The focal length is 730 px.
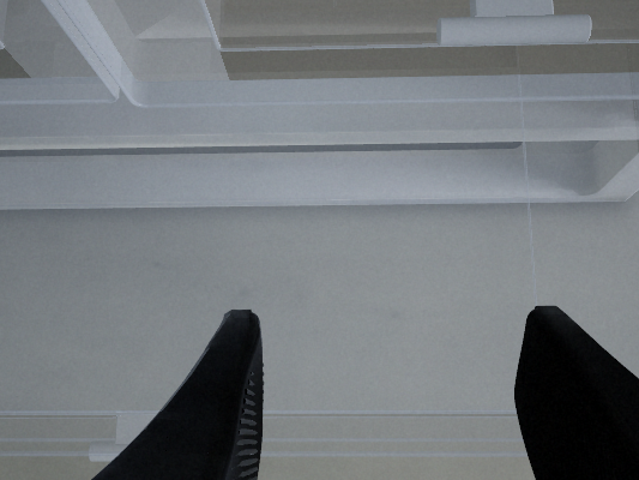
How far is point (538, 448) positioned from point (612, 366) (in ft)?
0.07

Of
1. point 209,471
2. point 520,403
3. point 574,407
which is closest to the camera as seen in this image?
point 209,471

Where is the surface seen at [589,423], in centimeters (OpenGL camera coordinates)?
(3.7, -2.5, -10.0)

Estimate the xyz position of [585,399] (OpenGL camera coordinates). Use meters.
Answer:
(0.037, -0.022, -0.102)

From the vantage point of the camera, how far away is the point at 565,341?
114 millimetres

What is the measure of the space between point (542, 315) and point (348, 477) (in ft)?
0.64

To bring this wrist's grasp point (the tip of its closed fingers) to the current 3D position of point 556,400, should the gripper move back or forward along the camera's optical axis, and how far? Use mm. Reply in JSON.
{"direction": "back", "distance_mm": 20}

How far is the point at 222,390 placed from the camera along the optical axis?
0.10 metres

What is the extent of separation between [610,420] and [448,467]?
21.2 cm

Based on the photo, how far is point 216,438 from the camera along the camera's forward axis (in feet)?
0.30

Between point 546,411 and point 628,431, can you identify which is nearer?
point 628,431

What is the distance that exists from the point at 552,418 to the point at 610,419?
2.1 centimetres

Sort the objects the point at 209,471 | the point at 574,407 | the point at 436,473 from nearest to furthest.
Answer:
the point at 209,471, the point at 574,407, the point at 436,473

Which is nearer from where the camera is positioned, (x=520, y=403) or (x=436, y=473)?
(x=520, y=403)

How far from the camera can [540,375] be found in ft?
0.39

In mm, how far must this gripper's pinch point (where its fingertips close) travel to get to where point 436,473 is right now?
182

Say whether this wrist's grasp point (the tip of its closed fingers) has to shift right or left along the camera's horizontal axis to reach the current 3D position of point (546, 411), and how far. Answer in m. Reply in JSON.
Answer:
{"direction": "right", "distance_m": 0.023}

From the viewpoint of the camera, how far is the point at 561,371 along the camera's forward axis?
0.11 metres

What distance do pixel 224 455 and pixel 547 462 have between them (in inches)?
2.26

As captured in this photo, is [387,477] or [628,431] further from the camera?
[387,477]

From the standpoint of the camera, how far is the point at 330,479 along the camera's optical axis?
0.972ft

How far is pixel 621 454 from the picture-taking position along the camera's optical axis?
9.0 centimetres

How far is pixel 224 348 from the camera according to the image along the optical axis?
0.370 feet

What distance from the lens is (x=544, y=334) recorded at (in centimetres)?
11.8

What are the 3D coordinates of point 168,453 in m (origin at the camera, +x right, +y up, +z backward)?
(-0.018, -0.026, -0.089)

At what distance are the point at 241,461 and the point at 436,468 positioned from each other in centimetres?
21.2

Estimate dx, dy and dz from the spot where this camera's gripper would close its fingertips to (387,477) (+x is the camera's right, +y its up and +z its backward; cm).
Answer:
(1.5, -7.6, -16.3)
